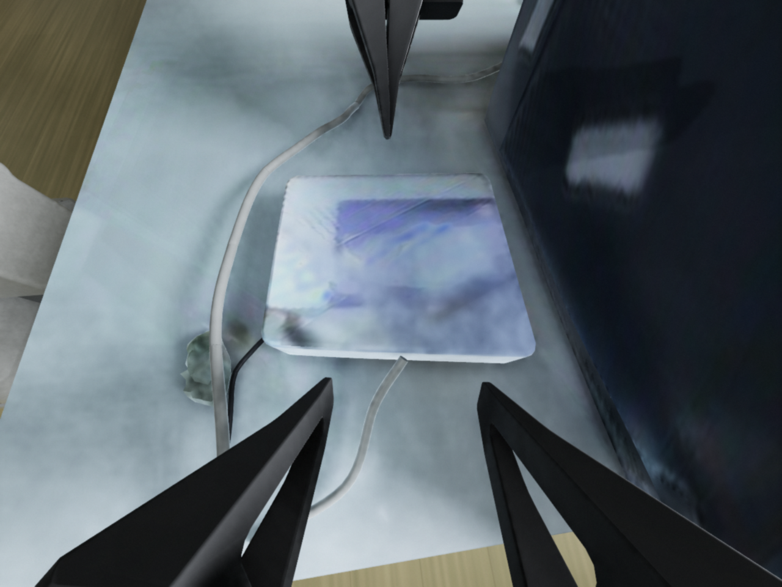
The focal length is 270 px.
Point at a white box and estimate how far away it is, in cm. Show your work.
Location: (366, 236)
Opposite edges: (272, 260), (514, 268)
Apparent span = √((514 − 272)² + (268 − 260)²) = 242 px
True span ≈ 13.9 cm
Depth = focal length × true span / apparent span = 270 × 13.9 / 242 = 15.5 cm
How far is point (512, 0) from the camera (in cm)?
33.0
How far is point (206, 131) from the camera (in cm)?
24.4
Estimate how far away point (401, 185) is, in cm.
17.5
